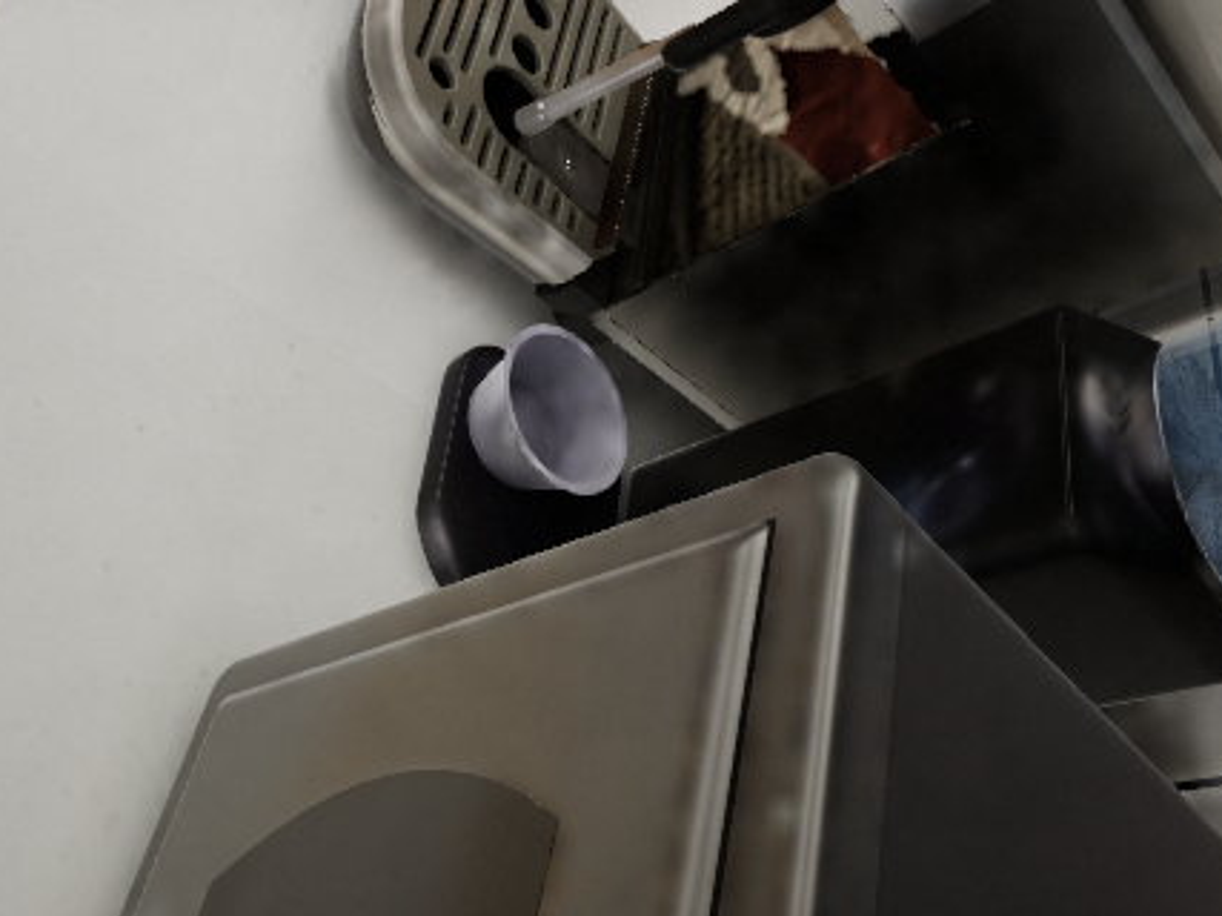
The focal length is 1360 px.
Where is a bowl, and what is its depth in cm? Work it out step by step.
Position in the image: (519, 416)
Edges: (548, 324), (548, 489)
Size in pixels = 489 - 324 = 165 px
Real size ≈ 7.2 cm
Distance from the camera = focal length × real size / size in pixels = 1360 × 7.2 / 165 = 59.3 cm
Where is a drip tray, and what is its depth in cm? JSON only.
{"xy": [393, 144], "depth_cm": 57.3}
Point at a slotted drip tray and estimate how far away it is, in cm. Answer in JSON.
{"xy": [539, 44], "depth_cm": 64.3}
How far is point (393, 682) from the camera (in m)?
0.366
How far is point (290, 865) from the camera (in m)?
0.348
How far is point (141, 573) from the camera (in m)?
0.460
